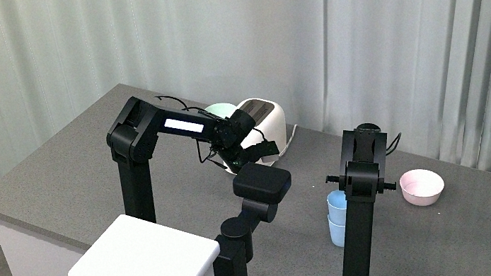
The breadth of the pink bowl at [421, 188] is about 12 centimeters.
